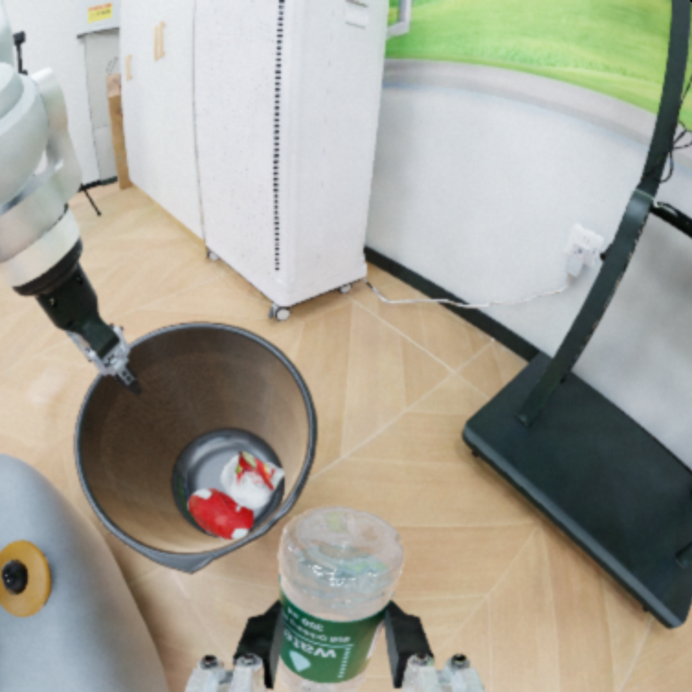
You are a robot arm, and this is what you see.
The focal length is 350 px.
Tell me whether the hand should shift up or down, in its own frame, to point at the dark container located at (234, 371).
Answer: Up
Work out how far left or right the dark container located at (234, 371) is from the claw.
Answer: Left by 11.9 cm
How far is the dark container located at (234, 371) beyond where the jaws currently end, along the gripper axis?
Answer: Approx. 24.6 cm
